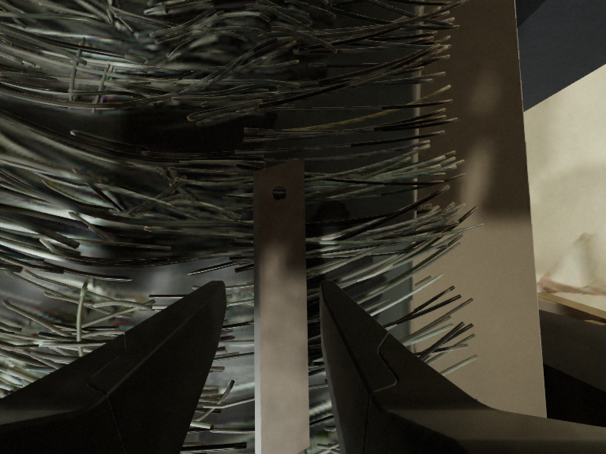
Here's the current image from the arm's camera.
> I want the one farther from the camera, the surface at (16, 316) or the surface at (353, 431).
the surface at (16, 316)
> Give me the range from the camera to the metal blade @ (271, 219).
0.105 meters
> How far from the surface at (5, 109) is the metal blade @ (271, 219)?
0.124 meters
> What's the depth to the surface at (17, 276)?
0.115 meters
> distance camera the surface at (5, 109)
0.124 meters
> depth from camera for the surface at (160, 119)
0.125 meters
